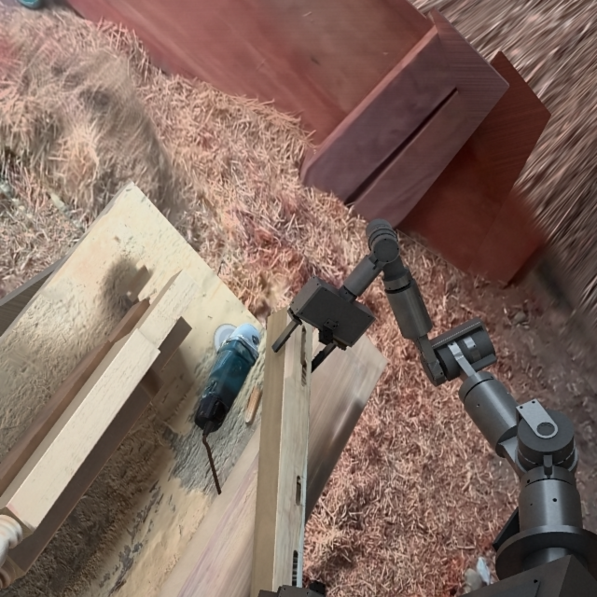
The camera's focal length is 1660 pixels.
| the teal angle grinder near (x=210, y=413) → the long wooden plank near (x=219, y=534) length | 0.27 m |
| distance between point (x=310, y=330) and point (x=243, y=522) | 0.49 m |
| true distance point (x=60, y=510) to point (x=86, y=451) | 0.12 m |
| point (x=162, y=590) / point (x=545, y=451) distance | 0.77 m |
